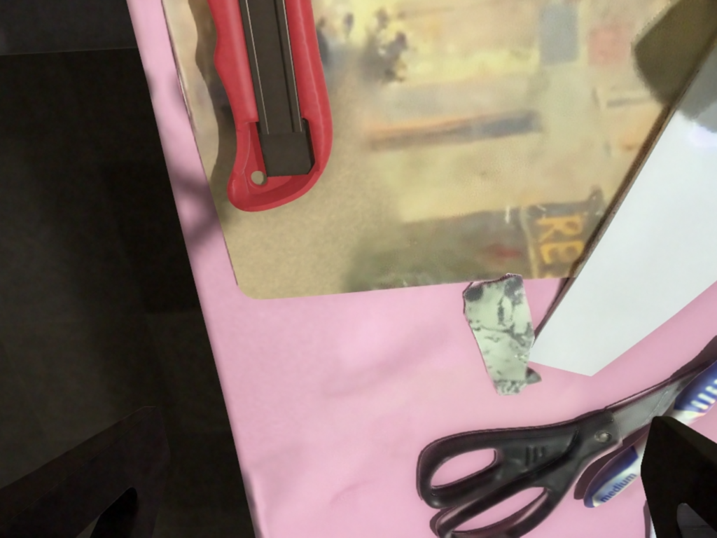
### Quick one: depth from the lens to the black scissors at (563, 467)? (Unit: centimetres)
It's 34.3 cm away.

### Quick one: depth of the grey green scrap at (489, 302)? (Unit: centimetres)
It's 29.8 cm away.

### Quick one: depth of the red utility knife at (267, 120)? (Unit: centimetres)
It's 24.0 cm away.

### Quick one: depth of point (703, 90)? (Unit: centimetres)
It's 24.3 cm away.

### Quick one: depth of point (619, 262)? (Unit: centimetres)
It's 28.0 cm away.

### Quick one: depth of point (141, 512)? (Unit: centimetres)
It's 10.8 cm away.

